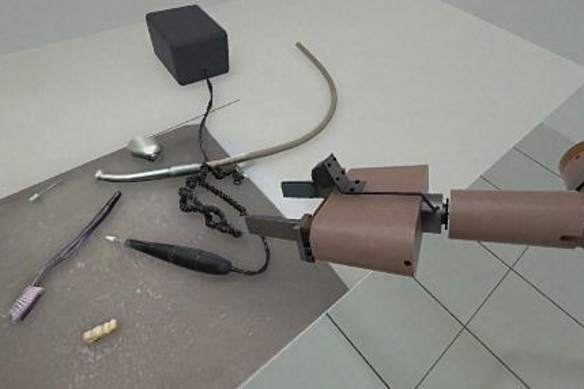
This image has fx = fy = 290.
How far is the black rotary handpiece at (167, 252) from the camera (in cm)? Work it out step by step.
Actual size ≈ 18.4 cm
Opposite edges: (106, 237), (238, 270)
Apparent size = √((238 − 106)² + (270 − 237)²) = 136 px
Depth = focal length × actual size ÷ apparent size = 290 × 18.4 ÷ 136 = 39.2 cm
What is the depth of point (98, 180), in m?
0.439
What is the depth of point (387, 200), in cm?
25.0
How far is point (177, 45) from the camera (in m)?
0.527
